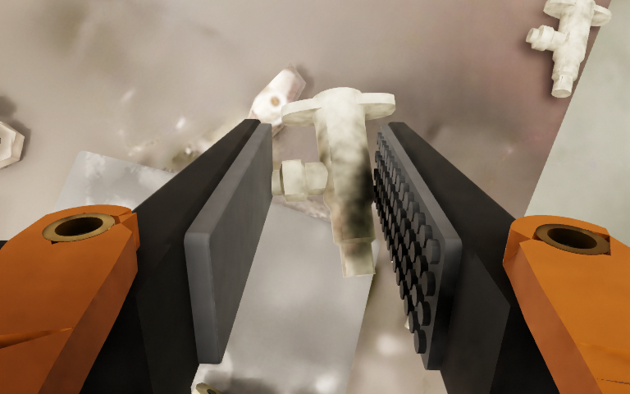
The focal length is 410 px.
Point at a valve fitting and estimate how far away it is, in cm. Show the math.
Pixel: (349, 191)
Endpoints: (272, 173), (373, 185)
Span in pixels = √((373 − 272)² + (185 − 173)²) = 102 px
Physical span ≈ 2.7 cm
Depth = focal length × physical span ÷ span in pixels = 410 × 2.7 ÷ 102 = 10.9 cm
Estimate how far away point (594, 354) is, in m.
0.025
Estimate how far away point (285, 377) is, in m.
0.147
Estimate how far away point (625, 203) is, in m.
1.010
